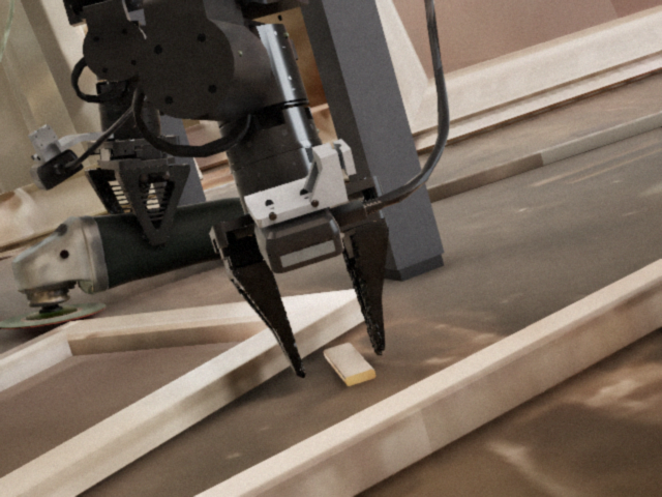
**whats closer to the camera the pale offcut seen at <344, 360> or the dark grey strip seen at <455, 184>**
pale offcut

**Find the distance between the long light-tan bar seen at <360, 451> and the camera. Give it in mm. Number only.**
639

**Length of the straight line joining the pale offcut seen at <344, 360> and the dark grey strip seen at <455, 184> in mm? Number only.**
552

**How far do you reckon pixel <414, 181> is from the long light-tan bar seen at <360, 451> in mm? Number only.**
196

